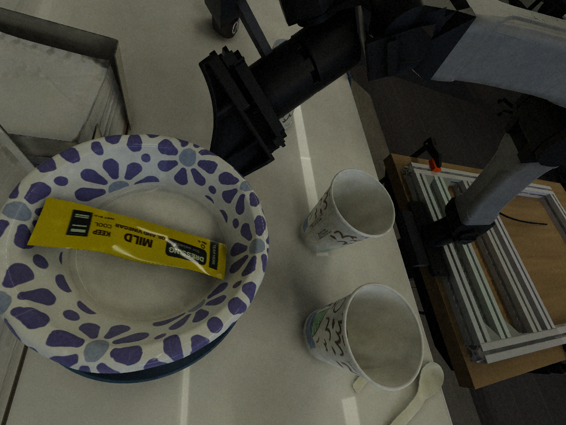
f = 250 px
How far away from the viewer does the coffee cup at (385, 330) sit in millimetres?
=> 275 mm.
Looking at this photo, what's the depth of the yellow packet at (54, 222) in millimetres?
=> 142 mm.
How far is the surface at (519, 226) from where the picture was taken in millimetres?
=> 850 mm.
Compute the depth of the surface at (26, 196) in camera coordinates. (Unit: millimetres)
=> 138 mm.
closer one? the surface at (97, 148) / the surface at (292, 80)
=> The surface at (97, 148).
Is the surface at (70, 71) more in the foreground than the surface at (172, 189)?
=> No.
